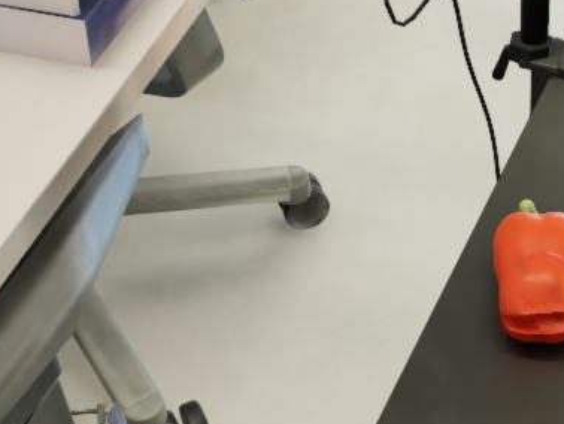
* **depth to the red bell pepper at pixel x=558, y=267:** 65cm
* **depth margin the spot at pixel x=146, y=163 over the spot at pixel x=206, y=27:** 61cm
* **the spot at pixel x=203, y=120 camera distance:** 195cm
* **depth at the spot at pixel x=400, y=242:** 173cm
* **estimated depth of the spot at pixel x=354, y=223:** 177cm
* **measured depth of the spot at pixel x=173, y=332:** 166cm
* **camera-to-spot at pixel x=427, y=368 distance:** 67cm
* **spatial distance the spot at pixel x=400, y=242 to the red bell pepper at pixel x=558, y=267:** 109cm
